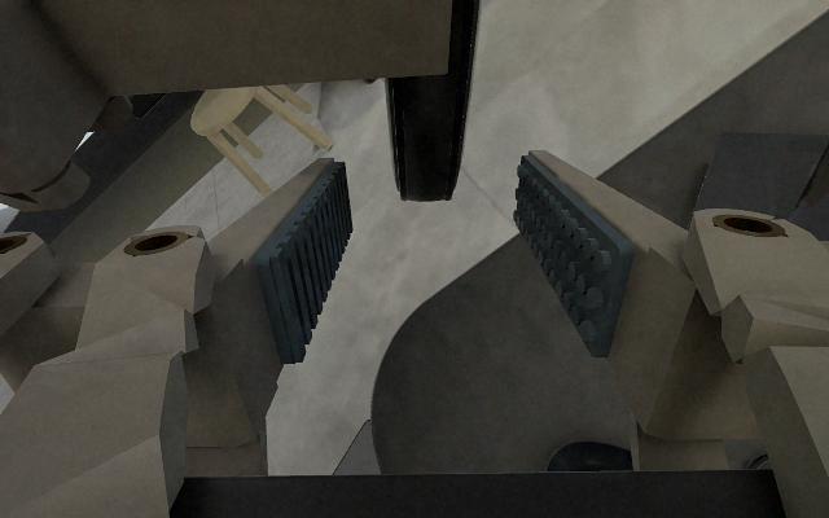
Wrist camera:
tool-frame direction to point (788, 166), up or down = down
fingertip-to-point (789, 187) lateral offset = right: 16.5 centimeters
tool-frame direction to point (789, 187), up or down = down
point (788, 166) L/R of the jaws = right
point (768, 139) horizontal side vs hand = right
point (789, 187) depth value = 17.5 centimeters
